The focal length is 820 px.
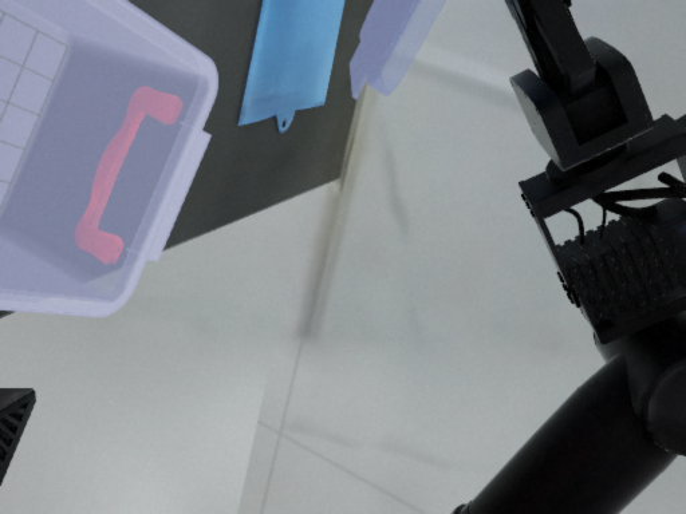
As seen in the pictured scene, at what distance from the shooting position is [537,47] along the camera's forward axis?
451mm

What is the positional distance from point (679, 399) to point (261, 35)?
1.219 ft

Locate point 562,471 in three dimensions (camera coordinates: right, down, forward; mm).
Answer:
(146, 143, 544)

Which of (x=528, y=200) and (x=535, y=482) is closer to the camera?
(x=528, y=200)

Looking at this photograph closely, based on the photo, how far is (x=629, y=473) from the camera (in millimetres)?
531

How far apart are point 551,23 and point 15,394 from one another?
339 millimetres

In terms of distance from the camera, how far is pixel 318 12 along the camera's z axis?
64.0 centimetres

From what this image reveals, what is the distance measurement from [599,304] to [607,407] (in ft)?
0.25

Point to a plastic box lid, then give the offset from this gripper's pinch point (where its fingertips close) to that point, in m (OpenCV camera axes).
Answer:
[399,30], offset (0.102, -0.069, 0.125)

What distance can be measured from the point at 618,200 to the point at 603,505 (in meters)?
0.20

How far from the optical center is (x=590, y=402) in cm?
54.5

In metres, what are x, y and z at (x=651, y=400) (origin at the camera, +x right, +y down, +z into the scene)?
(0.190, 0.089, 0.503)

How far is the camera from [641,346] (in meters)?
0.53

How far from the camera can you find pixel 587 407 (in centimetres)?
54.4

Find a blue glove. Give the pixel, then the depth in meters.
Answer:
(287,70), 0.634 meters

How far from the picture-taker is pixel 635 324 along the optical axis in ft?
1.69

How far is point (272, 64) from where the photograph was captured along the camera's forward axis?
0.61 metres

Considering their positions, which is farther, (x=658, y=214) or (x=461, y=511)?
(x=461, y=511)

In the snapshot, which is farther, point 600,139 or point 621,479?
point 621,479
